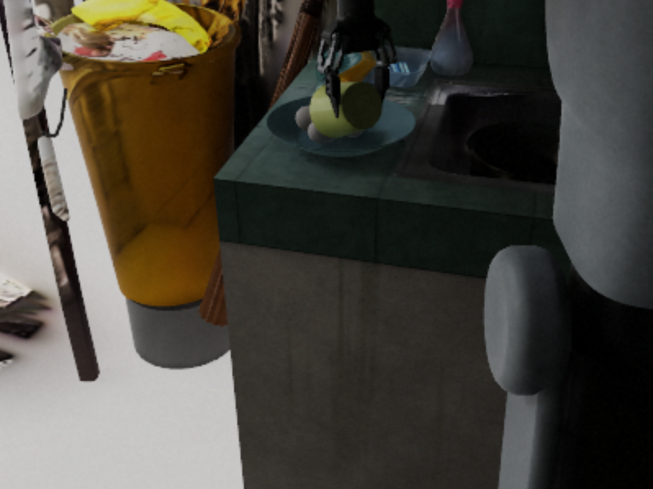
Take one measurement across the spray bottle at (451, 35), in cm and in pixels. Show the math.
Physical span ≈ 12.3 cm
Endpoints: (451, 8), (451, 74)
Span in pixels = 74 - 8 = 66 px
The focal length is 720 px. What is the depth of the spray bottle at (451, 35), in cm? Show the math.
Depth = focal length · physical span / span in pixels = 720 · 12.3 / 66 = 134.2 cm
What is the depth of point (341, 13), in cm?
94.0
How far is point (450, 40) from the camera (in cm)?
137.3
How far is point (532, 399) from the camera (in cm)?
67.9
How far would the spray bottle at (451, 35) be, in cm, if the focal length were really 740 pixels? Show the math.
Depth = focal length · physical span / span in pixels = 740 · 12.3 / 66 = 137.9 cm
